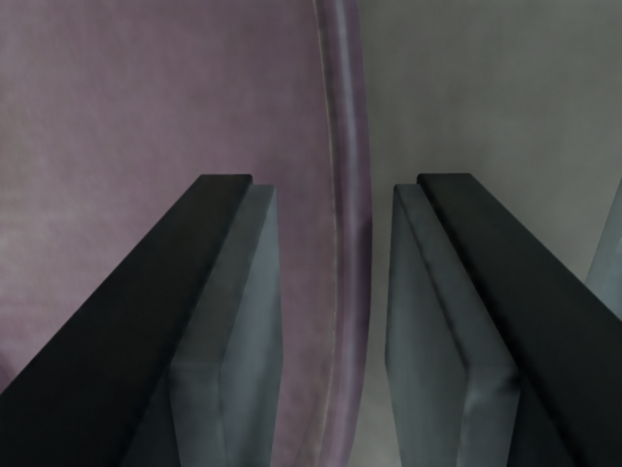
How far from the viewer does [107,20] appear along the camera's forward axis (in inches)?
4.25

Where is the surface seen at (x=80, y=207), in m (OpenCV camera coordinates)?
(-0.067, -0.008, 0.148)

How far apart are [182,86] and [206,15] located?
0.016 metres

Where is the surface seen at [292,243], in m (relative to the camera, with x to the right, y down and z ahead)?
(-0.003, 0.002, 0.091)

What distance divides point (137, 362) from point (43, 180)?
153mm

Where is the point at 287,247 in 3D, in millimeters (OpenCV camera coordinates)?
(-4, 3, 92)

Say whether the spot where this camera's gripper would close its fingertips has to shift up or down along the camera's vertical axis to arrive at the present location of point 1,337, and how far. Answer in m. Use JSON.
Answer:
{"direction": "down", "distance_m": 0.049}

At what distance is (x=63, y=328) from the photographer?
0.106 ft

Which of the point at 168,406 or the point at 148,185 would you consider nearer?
the point at 168,406

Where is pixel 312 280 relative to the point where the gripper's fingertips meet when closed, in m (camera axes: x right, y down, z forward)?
(-0.003, 0.002, 0.023)

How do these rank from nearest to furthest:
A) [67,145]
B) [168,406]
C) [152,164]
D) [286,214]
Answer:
[168,406]
[286,214]
[152,164]
[67,145]

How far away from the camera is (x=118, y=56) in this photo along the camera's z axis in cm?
11.0

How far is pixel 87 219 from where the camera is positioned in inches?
5.78

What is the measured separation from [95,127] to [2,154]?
7.5cm

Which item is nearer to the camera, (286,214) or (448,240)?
(448,240)

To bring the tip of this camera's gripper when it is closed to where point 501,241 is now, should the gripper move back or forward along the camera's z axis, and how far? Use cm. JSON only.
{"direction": "back", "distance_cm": 2.4}

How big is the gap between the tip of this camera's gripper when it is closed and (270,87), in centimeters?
3.5

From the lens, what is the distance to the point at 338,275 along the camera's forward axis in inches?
2.45

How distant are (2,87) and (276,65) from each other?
0.397 feet

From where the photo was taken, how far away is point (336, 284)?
0.064m

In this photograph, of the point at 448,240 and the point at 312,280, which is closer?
the point at 448,240

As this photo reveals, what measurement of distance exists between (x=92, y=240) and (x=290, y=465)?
0.282ft

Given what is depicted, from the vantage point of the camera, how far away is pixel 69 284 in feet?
0.571

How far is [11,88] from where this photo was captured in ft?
0.505

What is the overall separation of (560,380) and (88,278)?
6.21 inches

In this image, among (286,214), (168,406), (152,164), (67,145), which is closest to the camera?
(168,406)

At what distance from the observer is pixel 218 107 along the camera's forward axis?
0.305 ft
